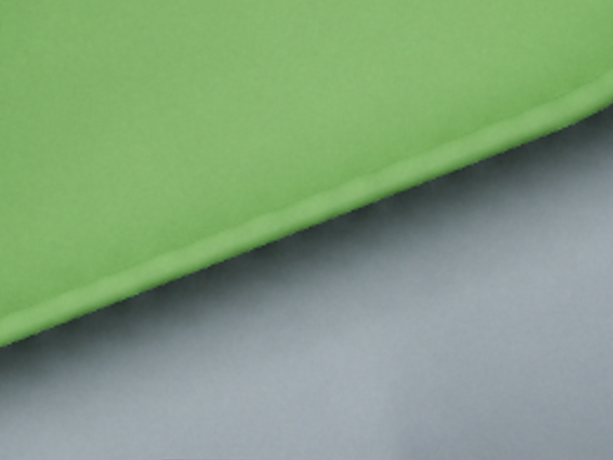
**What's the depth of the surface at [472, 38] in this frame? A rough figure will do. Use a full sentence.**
The distance from the camera to the surface at [472, 38] is 20 cm.

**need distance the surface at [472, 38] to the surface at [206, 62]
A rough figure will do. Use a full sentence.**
A straight line from the surface at [472, 38] to the surface at [206, 62] would be 4 cm long.

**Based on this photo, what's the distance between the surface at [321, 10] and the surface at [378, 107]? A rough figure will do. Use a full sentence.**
The surface at [321, 10] and the surface at [378, 107] are 2 cm apart.

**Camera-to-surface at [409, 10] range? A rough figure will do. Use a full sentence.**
The camera depth at the surface at [409, 10] is 21 cm.

